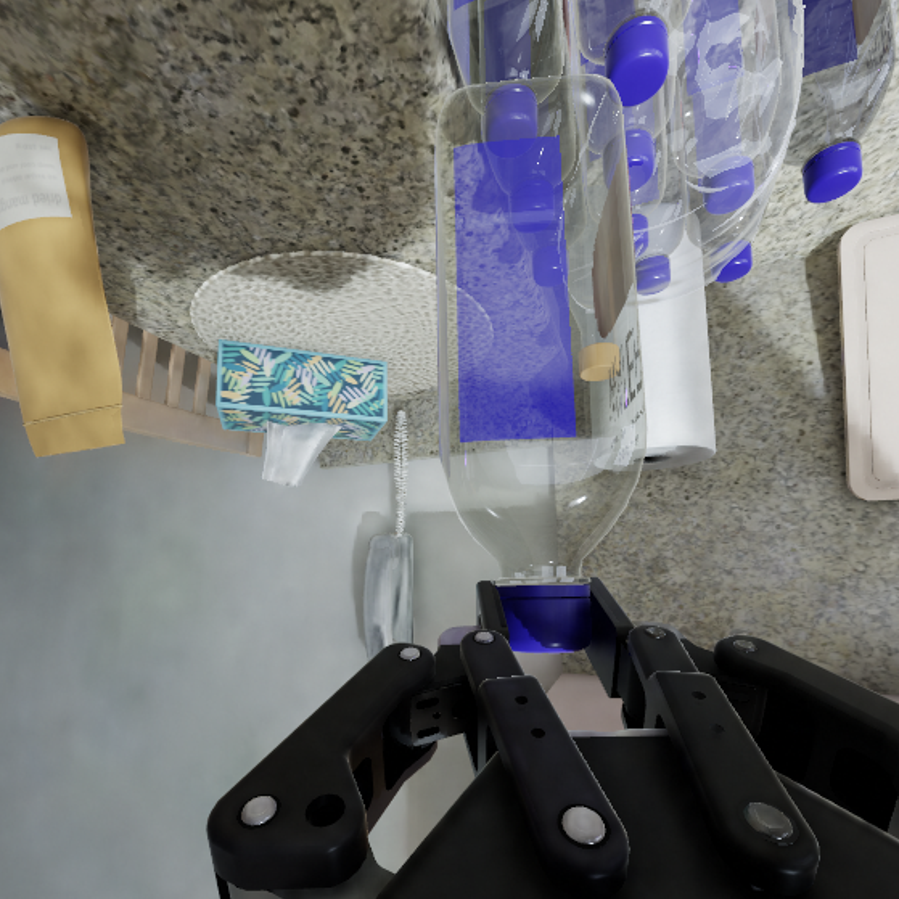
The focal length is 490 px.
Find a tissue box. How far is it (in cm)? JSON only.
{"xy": [272, 396], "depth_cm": 66.5}
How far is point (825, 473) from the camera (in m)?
0.654
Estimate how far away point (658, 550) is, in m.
0.723
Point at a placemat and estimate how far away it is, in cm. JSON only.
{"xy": [269, 298], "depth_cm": 55.5}
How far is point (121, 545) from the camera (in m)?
1.197
